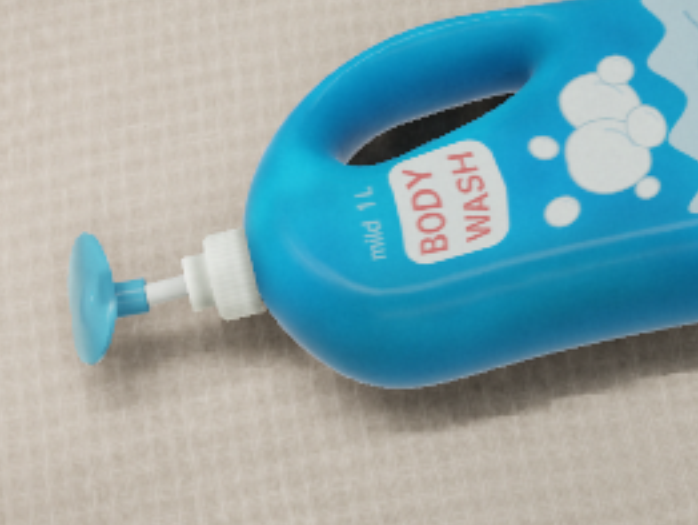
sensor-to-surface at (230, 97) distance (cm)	99
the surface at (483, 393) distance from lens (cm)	91
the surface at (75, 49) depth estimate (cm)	101
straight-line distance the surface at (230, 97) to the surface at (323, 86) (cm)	8
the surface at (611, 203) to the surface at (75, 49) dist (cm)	26
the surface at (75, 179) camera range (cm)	98
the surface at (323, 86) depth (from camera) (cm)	92
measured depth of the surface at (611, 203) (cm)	87
